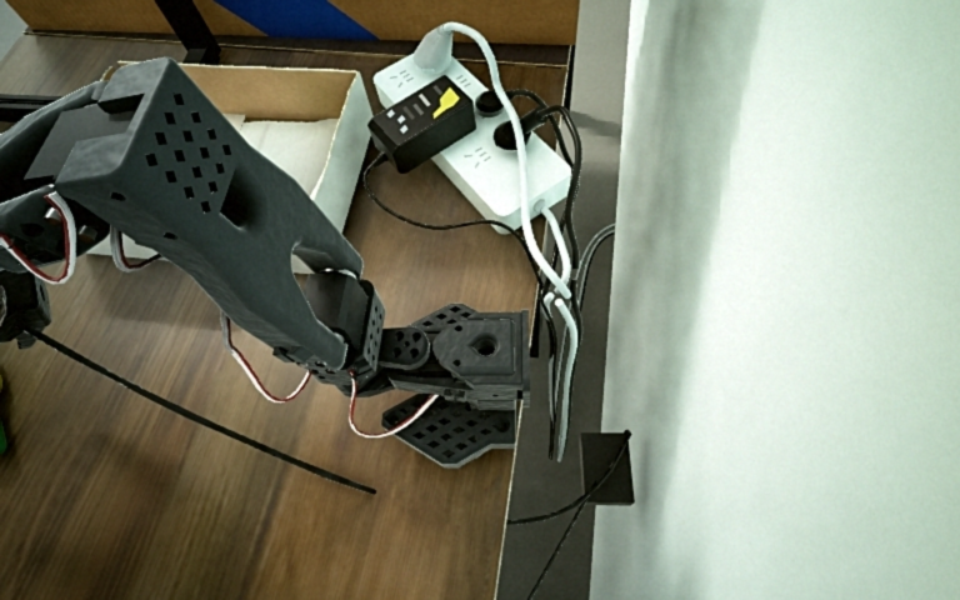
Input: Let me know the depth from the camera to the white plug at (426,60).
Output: The white plug at (426,60) appears at a camera distance of 48.4 centimeters.
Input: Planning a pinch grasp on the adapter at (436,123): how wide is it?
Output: To fit around the adapter at (436,123), the fingers should spread 5.2 centimeters.
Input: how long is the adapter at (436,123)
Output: The longest visible dimension of the adapter at (436,123) is 8.6 centimeters.
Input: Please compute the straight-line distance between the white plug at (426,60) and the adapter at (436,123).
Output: The estimated distance from the adapter at (436,123) to the white plug at (426,60) is 9.0 centimeters.
